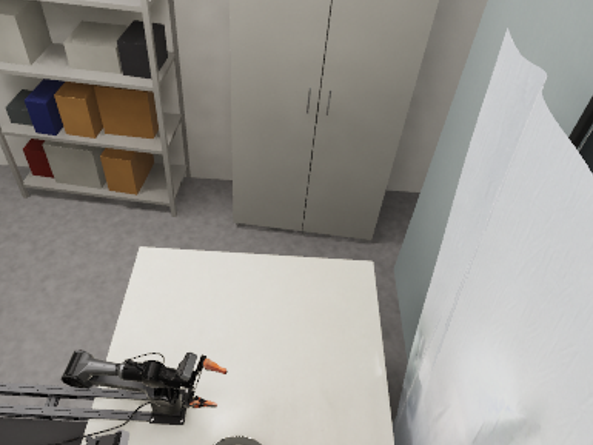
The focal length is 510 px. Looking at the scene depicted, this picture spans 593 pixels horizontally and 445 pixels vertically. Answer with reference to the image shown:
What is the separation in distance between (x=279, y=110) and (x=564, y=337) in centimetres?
197.0

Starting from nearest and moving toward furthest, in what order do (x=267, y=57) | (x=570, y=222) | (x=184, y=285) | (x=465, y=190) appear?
(x=570, y=222)
(x=465, y=190)
(x=184, y=285)
(x=267, y=57)

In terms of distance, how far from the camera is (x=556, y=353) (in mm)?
932

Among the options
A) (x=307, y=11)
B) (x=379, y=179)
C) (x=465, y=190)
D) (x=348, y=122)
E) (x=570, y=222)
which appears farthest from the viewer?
(x=379, y=179)

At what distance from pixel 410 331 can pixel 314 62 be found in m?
1.463

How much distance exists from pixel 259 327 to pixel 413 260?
1132mm

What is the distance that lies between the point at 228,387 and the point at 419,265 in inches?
50.27

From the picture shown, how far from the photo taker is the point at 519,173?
1097mm

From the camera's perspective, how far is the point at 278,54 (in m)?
2.414

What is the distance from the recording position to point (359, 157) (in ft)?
9.187

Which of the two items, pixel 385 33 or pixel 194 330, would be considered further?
pixel 385 33

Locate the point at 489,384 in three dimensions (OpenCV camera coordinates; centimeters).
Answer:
(45.5, 38.3, 120.9)

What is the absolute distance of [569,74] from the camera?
1391mm

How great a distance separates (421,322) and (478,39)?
1152 mm

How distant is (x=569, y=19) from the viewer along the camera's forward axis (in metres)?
1.411

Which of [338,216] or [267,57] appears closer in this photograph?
[267,57]

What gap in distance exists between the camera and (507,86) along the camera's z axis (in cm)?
119.9

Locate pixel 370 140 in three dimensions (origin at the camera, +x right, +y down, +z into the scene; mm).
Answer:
(390, -431, 2713)

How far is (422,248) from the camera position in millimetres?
2595

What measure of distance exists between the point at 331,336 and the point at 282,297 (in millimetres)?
254

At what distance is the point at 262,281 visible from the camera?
209.0 cm

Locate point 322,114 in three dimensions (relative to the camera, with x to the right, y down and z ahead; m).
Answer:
(0.133, -0.552, 2.626)
